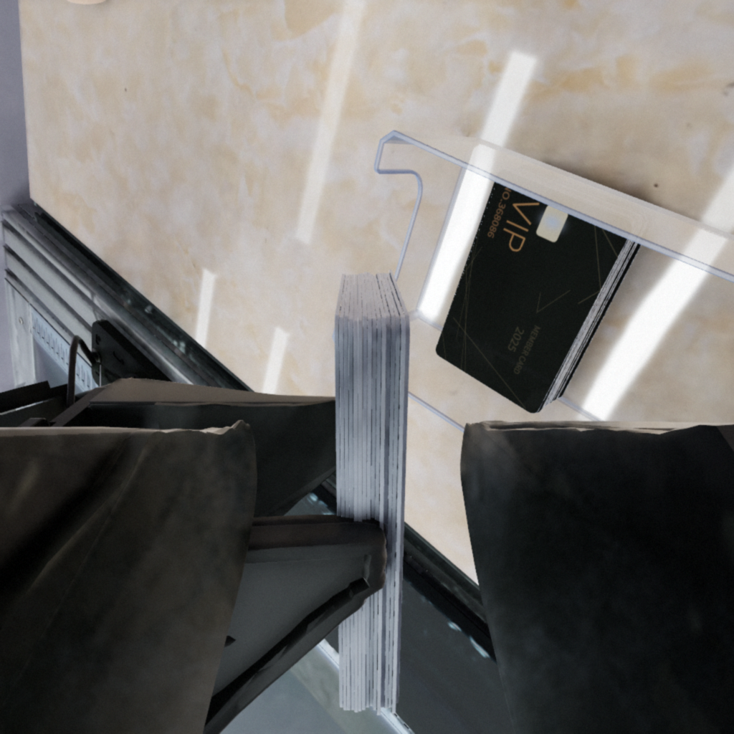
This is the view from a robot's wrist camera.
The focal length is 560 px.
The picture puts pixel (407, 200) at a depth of 27.7 centimetres.
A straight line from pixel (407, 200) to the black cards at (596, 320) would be 11.1 centimetres long.
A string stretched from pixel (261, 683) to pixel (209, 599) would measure 5.0 centimetres.
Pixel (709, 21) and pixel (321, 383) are 25.7 centimetres apart.
